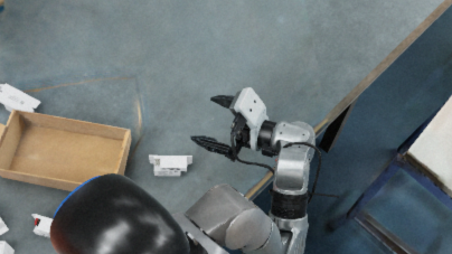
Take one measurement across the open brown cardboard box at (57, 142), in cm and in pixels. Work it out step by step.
Real size ~ 13.5 cm
Endpoints: (50, 186), (62, 117)
Apparent size = sqrt((62 - 50)**2 + (186 - 117)**2) = 70 px
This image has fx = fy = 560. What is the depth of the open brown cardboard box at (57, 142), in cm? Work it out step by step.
Depth = focal length * real size / apparent size = 560 * 13.5 / 70 = 108.0 cm
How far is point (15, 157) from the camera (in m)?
1.098
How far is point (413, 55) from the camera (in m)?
2.256
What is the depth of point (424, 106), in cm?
215.5
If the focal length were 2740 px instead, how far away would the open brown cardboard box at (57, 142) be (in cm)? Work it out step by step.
Depth = focal length * real size / apparent size = 2740 * 13.5 / 70 = 528.4 cm
